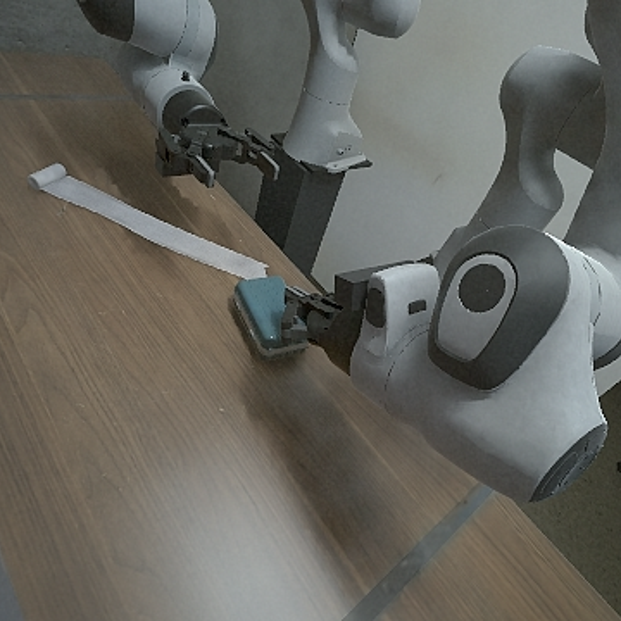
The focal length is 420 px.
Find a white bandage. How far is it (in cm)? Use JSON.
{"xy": [166, 235], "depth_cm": 65.9}
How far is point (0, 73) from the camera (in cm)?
85.8
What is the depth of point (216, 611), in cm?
35.2
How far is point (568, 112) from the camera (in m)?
0.562
